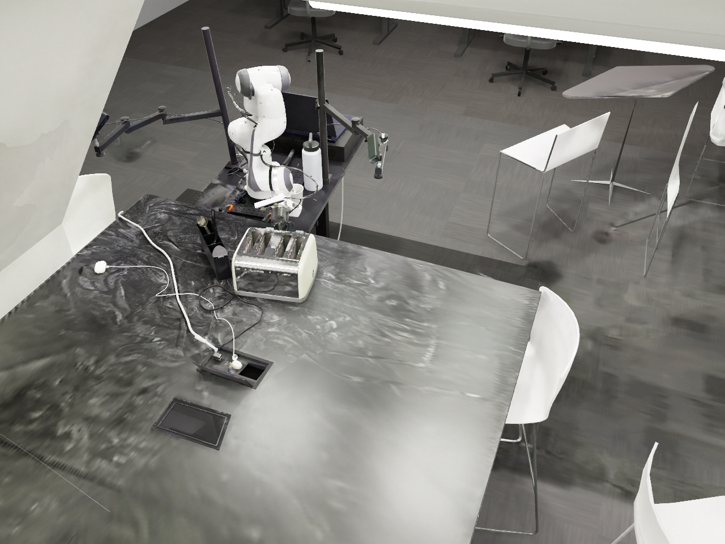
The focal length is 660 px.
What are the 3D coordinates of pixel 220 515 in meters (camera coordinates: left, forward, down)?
(0.389, 1.797, 0.669)

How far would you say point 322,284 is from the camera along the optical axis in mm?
2545

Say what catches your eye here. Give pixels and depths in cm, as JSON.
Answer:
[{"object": "cream chrome toaster", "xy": [259, 275], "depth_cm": 240.5}]

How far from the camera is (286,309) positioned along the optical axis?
2.432 metres

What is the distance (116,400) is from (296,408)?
0.579m

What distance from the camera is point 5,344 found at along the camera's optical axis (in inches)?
89.85

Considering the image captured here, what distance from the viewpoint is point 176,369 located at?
220.1cm

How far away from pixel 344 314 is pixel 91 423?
3.012ft

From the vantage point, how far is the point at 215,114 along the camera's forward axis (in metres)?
3.174

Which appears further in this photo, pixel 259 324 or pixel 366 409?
pixel 259 324

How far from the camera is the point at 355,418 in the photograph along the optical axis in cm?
205.3

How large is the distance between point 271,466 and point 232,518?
0.185 m

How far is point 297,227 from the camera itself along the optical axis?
2974mm

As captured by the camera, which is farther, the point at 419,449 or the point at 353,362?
the point at 353,362

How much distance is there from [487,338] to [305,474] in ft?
2.700

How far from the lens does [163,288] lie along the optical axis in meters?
2.516

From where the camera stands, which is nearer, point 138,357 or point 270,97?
point 138,357

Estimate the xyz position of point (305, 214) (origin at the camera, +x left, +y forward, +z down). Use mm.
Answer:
(268, 3054, -268)
